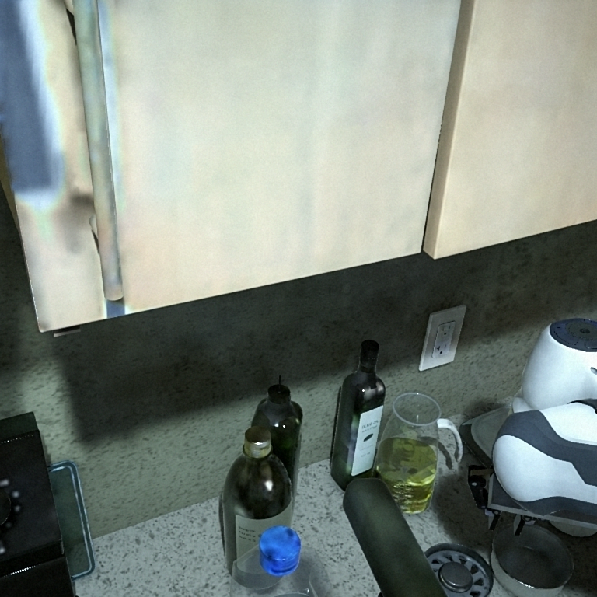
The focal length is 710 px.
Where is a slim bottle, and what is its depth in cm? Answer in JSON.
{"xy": [356, 462], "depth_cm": 108.8}
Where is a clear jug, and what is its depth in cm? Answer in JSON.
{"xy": [415, 470], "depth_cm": 104.7}
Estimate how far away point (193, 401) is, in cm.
98.0
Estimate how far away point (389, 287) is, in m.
1.04
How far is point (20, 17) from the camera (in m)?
0.37
